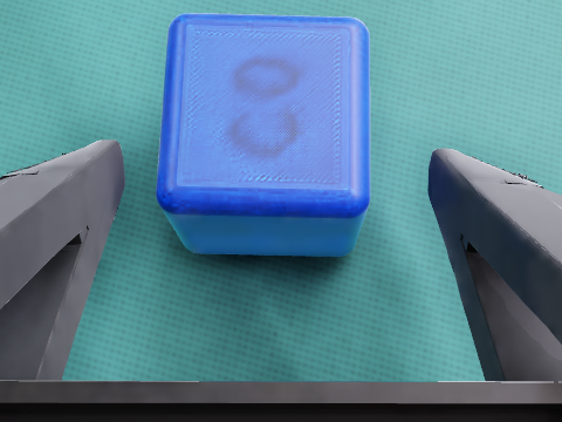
<question>Camera distance of the blue block at pixel (247, 99)? Reply in plain English.</question>
<answer>Roughly 14.6 cm.</answer>
<question>Camera distance of the spot at pixel (561, 371)? Reply in plain English.</question>
<answer>Roughly 12.9 cm.</answer>
<question>Camera distance of the spot at pixel (95, 194)? Reply in plain English.</question>
<answer>Roughly 14.6 cm.</answer>
